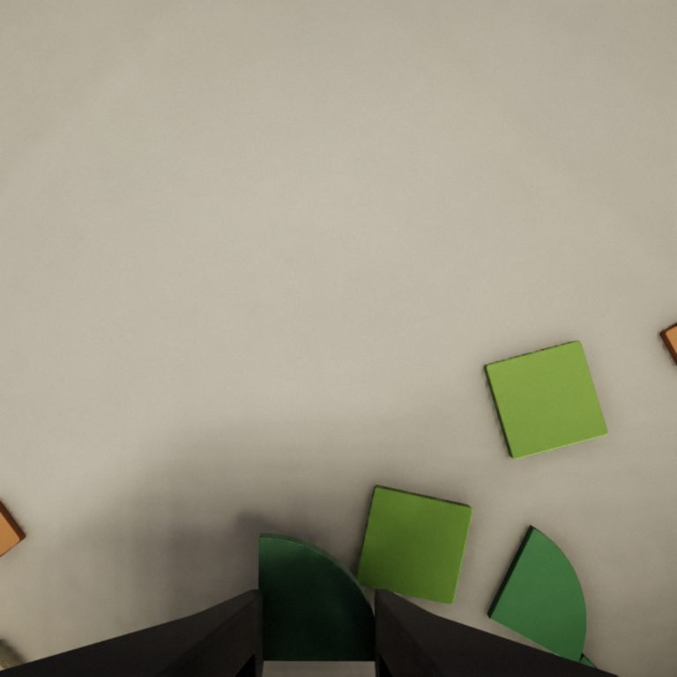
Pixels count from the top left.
How much approach distance remains between the fingertips and the loose quarter circle seen at (536, 611)? Roughly is fine.
3 cm
In tool terms, how much left/right and up/down until the tool tip points at the loose green square seen at (407, 527)?
[a] 2 cm to the right; 1 cm up [b] 2 cm to the left; 1 cm up
[a]
Where does the green square tile seen at (551, 392) sit laterally compared with the fingertips?
[a] 6 cm to the left [b] 6 cm to the right
[b]
For alignment with the loose quarter circle seen at (536, 611), what lateral step should the arm take?
[a] 6 cm to the left [b] 6 cm to the right
[b]
How far must the end effector move forward until its tips are level with the green square tile seen at (551, 392)?
[a] 8 cm [b] 4 cm
[b]
Along the direction of approach, how far does the loose green square seen at (407, 527) lie ahead of the tips?
[a] 2 cm [b] 6 cm [c] 3 cm [d] 11 cm
[c]
